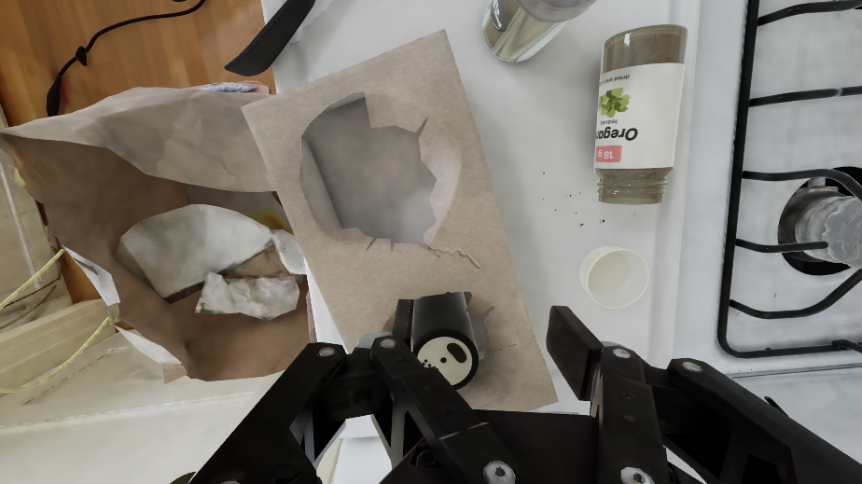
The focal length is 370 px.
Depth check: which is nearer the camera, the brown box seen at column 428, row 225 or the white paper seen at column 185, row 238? the brown box
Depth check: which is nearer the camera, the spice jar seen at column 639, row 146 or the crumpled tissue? the spice jar
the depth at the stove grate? about 11.1 inches
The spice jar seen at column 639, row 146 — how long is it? about 4.0 inches
